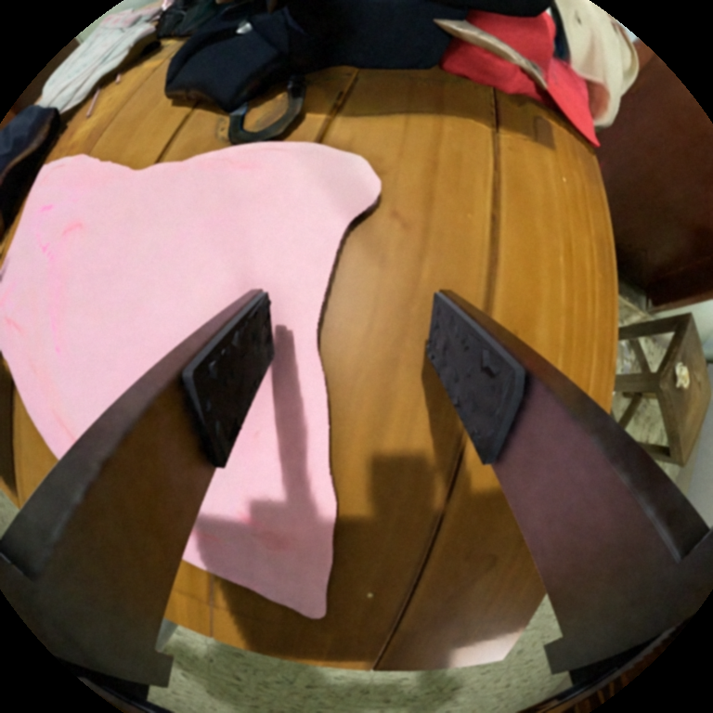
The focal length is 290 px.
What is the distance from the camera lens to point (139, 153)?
0.398 ft

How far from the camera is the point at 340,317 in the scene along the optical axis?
0.119m

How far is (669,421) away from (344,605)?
974 mm

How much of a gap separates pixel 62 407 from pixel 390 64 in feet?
0.946

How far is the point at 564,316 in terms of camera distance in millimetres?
124

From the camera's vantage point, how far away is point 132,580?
0.020 metres

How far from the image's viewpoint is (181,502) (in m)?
0.036

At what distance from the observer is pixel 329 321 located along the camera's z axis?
11.9cm

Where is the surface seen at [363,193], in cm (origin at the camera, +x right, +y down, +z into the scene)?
(0.3, -7.2, 11.6)

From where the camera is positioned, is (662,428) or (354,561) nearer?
(354,561)

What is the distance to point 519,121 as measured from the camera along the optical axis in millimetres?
134

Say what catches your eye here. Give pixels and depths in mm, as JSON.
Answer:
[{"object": "wooden stool", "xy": [676, 400], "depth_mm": 452}]

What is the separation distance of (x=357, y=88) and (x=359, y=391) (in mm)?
182

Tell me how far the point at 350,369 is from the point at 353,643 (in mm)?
155

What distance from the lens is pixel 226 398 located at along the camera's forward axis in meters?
0.054

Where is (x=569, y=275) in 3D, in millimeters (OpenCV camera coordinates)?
(116, -44, 126)

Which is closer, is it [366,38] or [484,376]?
[484,376]

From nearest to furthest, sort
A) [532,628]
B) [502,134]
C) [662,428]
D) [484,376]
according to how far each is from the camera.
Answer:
[484,376] → [502,134] → [532,628] → [662,428]
